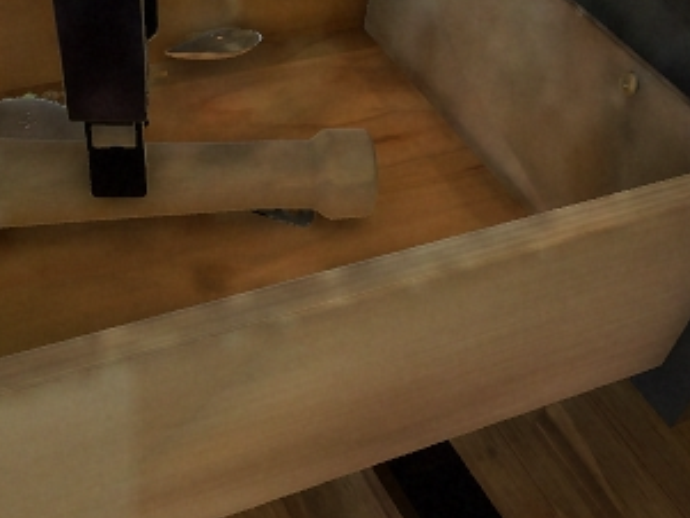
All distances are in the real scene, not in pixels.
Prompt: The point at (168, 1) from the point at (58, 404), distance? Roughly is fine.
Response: 29 cm.

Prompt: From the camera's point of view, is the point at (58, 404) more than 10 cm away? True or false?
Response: True.

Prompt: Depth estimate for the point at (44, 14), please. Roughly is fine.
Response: 44 cm.

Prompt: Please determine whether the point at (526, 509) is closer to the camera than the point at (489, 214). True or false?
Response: False.

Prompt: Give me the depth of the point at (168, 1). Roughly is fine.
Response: 46 cm.

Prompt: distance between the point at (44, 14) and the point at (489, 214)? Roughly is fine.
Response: 23 cm.

